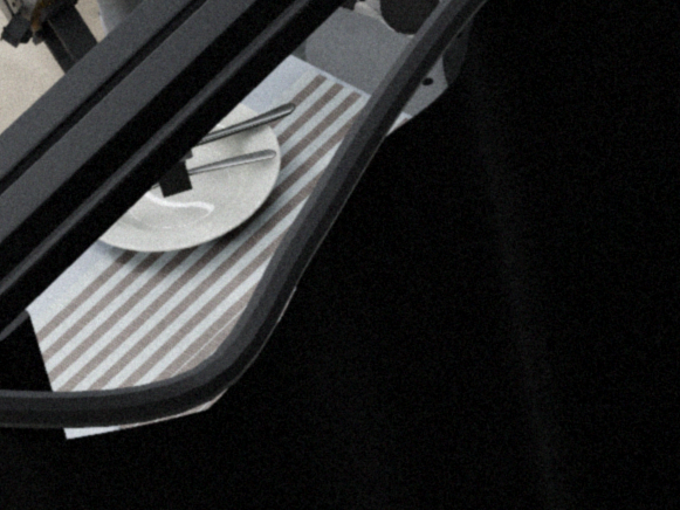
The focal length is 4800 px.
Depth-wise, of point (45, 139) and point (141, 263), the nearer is point (45, 139).
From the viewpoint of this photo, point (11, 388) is nine feet away.
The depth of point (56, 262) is nine feet.
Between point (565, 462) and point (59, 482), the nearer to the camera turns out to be point (59, 482).
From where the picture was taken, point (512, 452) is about ten feet away.
